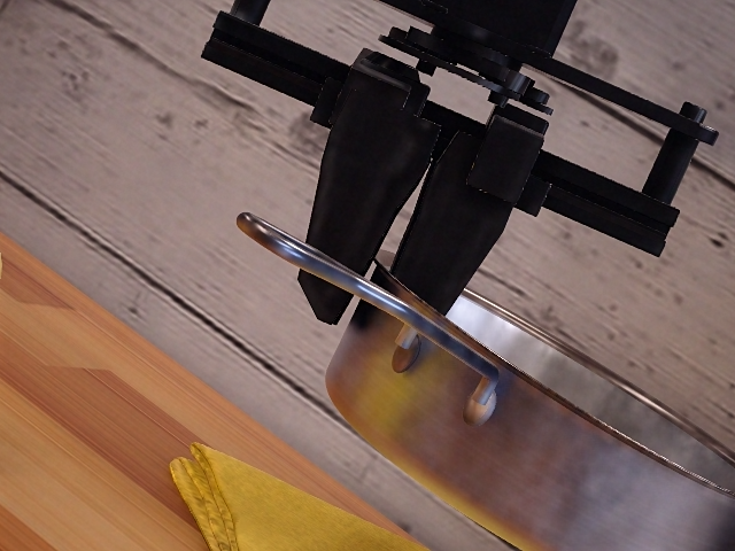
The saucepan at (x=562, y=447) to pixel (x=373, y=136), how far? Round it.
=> ~7 cm
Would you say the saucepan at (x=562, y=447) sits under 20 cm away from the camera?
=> No
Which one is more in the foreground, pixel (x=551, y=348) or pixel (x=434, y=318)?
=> Pixel (x=434, y=318)
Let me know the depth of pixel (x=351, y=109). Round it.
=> ~39 cm
